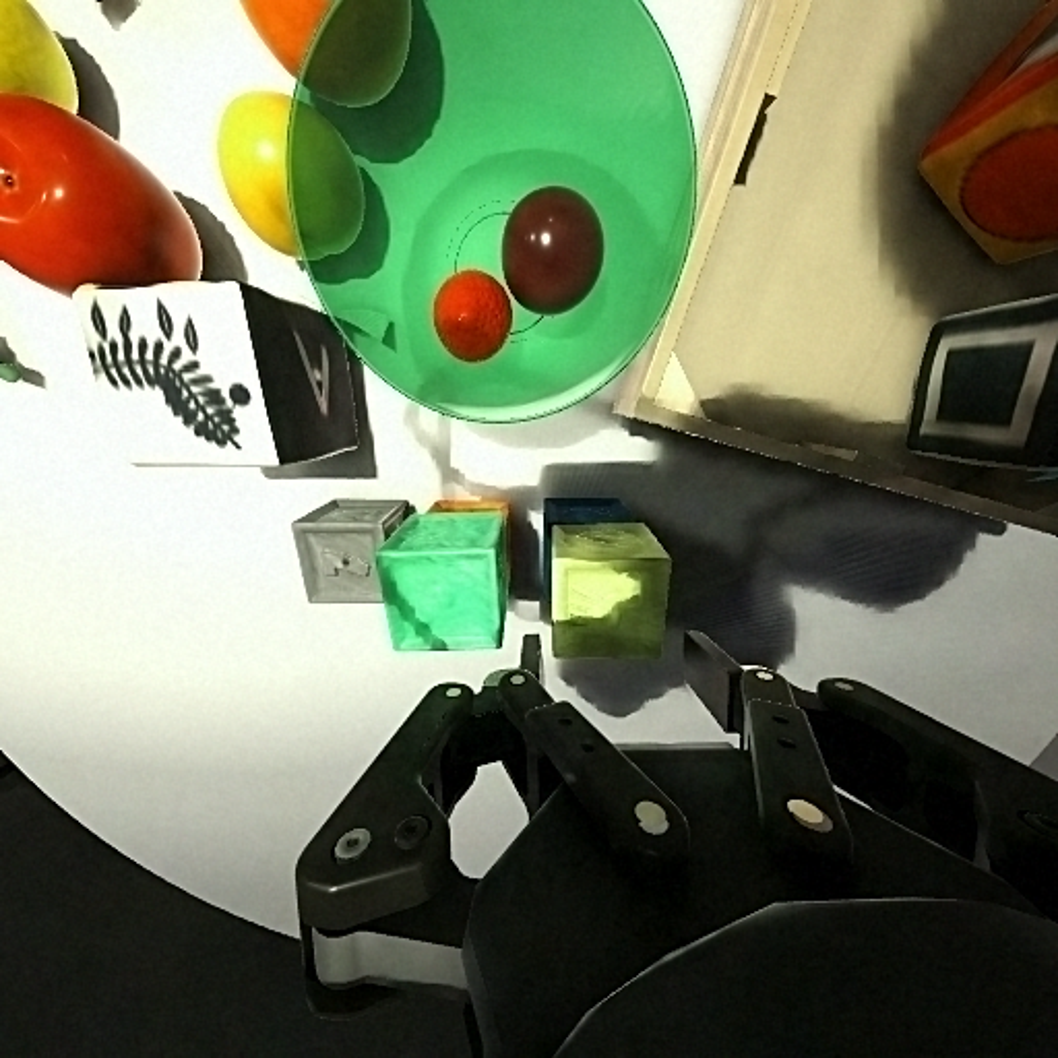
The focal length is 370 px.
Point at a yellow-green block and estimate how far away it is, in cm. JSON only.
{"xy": [620, 573], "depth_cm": 17.0}
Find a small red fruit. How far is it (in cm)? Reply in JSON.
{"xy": [486, 323], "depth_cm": 18.8}
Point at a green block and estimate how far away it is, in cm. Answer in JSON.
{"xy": [459, 598], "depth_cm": 17.3}
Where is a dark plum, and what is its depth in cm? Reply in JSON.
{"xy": [571, 249], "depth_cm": 16.9}
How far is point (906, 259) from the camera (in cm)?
21.1
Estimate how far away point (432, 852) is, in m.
0.060
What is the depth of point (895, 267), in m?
0.212
